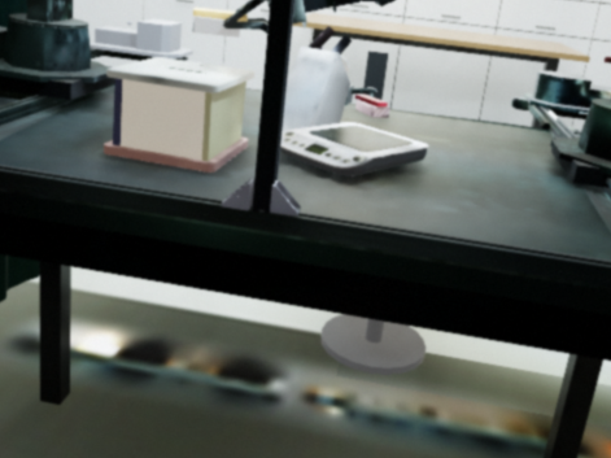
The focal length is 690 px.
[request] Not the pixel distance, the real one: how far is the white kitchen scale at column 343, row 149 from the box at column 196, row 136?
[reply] Approximately 195 millimeters.
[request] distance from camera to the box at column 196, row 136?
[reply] Approximately 849 millimeters.
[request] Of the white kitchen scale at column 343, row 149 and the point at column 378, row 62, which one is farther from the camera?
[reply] The point at column 378, row 62.
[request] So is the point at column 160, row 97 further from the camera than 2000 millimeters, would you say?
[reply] No.
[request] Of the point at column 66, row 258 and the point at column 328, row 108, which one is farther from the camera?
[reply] The point at column 328, row 108.
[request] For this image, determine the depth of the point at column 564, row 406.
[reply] Approximately 1409 millimeters.
